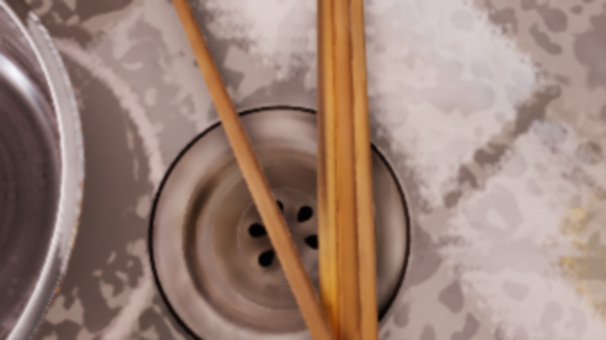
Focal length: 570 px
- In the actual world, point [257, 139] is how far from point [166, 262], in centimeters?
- 7 centimeters
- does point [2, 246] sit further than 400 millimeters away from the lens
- No
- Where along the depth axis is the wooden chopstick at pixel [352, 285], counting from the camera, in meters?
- Looks like 0.24 meters.
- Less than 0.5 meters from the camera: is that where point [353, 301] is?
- Yes
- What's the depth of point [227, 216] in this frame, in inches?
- Estimated at 11 inches.
